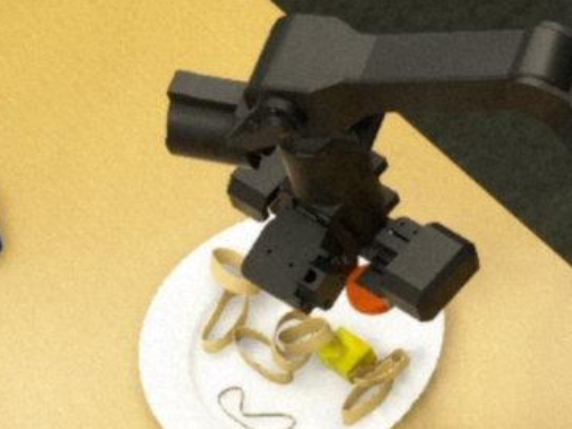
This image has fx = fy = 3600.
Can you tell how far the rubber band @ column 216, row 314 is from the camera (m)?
About 2.62 meters
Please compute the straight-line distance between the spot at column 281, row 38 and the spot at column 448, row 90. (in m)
About 0.13 meters
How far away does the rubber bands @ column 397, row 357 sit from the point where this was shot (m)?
About 2.56 meters
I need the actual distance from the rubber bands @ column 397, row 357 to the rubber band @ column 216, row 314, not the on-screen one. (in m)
About 0.15 meters
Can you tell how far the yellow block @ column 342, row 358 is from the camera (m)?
About 2.56 meters
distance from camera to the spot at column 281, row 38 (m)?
About 2.32 meters
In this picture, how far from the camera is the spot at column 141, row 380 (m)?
About 2.62 meters
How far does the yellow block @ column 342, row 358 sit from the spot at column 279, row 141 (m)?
About 0.27 meters
